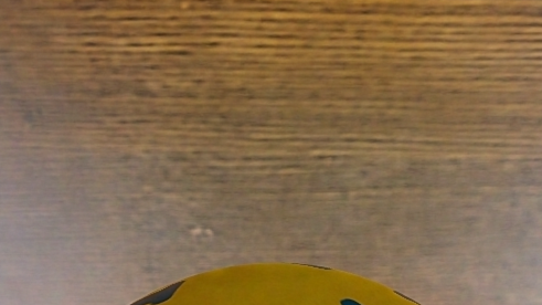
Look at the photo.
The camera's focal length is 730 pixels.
* **the surface at (492, 304) depth:** 218 mm
* **the surface at (187, 214) depth estimate:** 213 mm
* **viewer distance to the surface at (191, 137):** 205 mm
* **direct distance the surface at (191, 137)–the surface at (492, 304):** 103 mm
* **depth of the surface at (74, 128):** 206 mm
* **the surface at (181, 104) to the surface at (509, 41) dist:** 89 mm
* **the surface at (181, 104) depth:** 202 mm
* **the surface at (509, 41) distance to camera:** 190 mm
